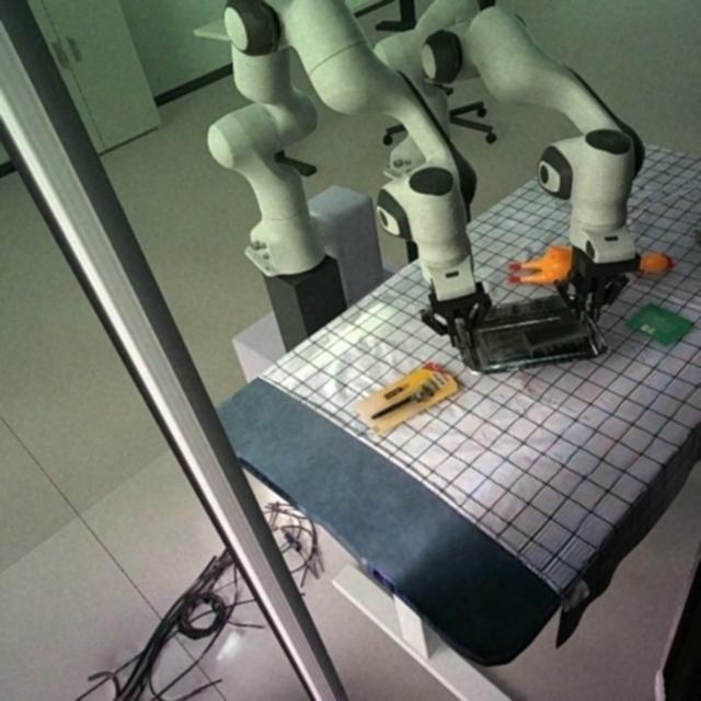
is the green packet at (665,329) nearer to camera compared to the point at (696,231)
yes
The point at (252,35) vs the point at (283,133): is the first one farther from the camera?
no
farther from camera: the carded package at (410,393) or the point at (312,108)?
the point at (312,108)
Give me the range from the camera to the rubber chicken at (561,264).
4.5 feet
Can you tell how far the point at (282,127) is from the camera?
4.5 feet
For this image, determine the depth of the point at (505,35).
3.9 feet
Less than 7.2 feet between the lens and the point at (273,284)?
yes
